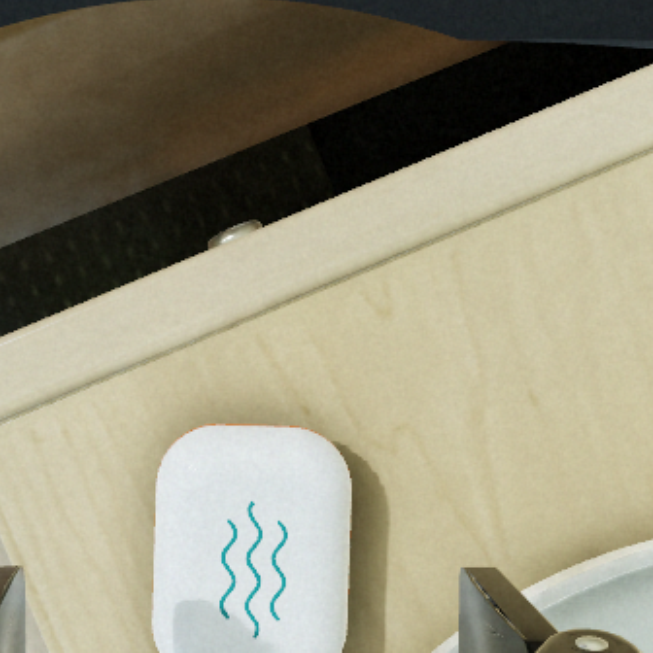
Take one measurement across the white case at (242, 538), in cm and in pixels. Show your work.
Physical size ~ 4.3 cm
Edges: (155, 536), (349, 542)
Apparent size = sqrt((349 - 155)**2 + (542 - 536)**2) = 194 px
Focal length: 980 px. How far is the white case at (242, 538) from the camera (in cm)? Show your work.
Distance = focal length * physical size / apparent size = 980 * 4.3 / 194 = 21.7 cm
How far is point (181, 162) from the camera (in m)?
0.79
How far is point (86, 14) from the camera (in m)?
0.29
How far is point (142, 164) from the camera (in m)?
0.70
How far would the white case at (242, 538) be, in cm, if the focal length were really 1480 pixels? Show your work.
Distance = focal length * physical size / apparent size = 1480 * 4.3 / 194 = 32.8 cm
